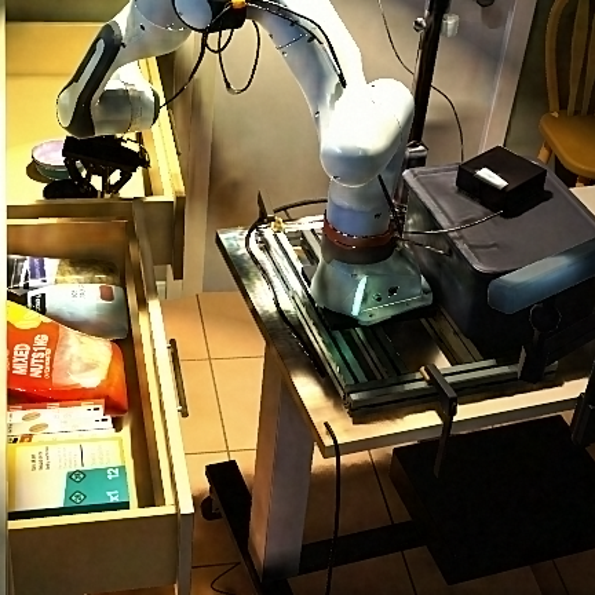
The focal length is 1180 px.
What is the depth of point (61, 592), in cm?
165.2
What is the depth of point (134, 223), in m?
2.152
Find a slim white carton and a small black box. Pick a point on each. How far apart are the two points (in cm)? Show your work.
Slim white carton: at (39, 415), depth ≈ 178.7 cm
Small black box: at (510, 183), depth ≈ 212.2 cm
Difference across the image ≈ 84.4 cm
Depth difference = 212.2 − 178.7 = 33.5 cm
Distance = √(difference across the image² + depth difference²) = √(84.4² + 33.5²) = 90.8 cm
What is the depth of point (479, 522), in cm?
255.4
